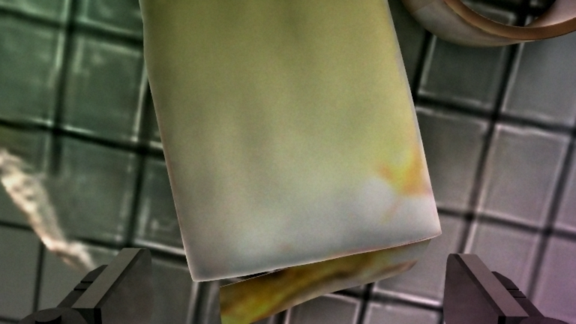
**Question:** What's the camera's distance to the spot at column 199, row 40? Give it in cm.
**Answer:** 18.0 centimetres, roughly.

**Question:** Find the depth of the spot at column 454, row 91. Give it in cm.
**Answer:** 22.7 centimetres from the camera.

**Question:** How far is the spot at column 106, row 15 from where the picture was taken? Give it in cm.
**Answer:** Roughly 22.3 centimetres.

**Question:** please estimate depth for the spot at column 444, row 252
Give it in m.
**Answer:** Around 0.240 metres.

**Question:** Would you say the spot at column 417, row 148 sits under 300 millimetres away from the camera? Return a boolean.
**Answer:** True

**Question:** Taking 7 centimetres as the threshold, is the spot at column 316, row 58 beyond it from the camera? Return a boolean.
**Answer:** True

